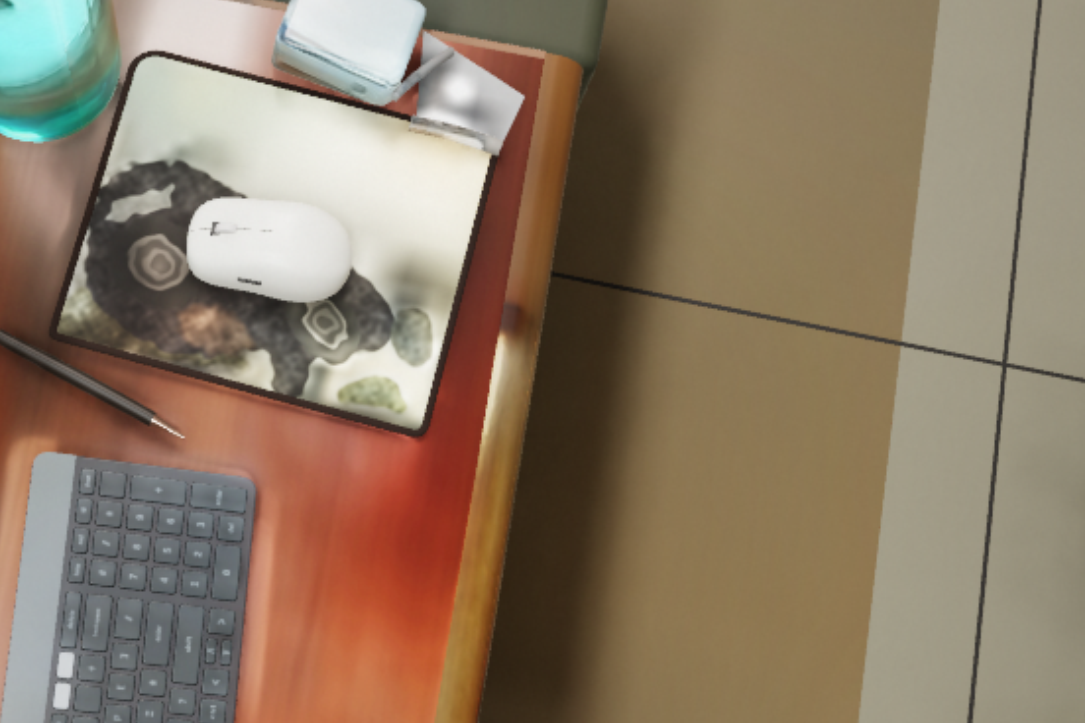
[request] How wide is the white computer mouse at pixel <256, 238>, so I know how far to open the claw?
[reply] 5.9 cm
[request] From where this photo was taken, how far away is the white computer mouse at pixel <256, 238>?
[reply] 111.1 cm
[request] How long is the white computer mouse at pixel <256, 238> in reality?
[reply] 10.3 cm
